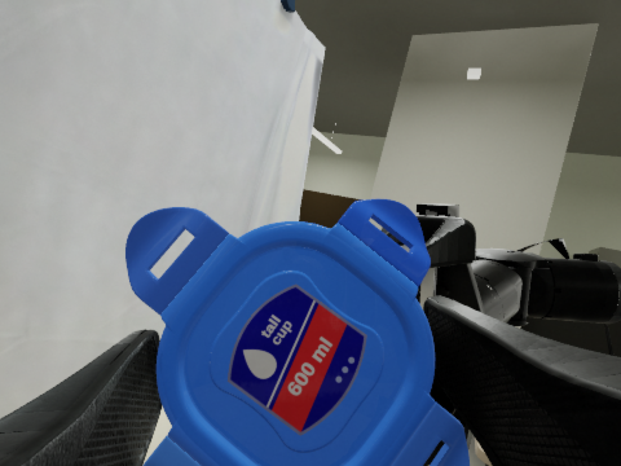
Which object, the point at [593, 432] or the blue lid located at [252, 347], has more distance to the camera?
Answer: That would be the blue lid located at [252, 347].
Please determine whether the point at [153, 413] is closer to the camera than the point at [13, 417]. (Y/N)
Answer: N
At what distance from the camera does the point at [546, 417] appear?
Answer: Its depth is about 0.071 metres.
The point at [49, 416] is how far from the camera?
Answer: The camera is 0.067 metres from the point at [49, 416].
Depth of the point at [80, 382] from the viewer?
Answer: It's roughly 0.079 metres from the lens.
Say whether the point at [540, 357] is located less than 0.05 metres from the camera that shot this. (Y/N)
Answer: N
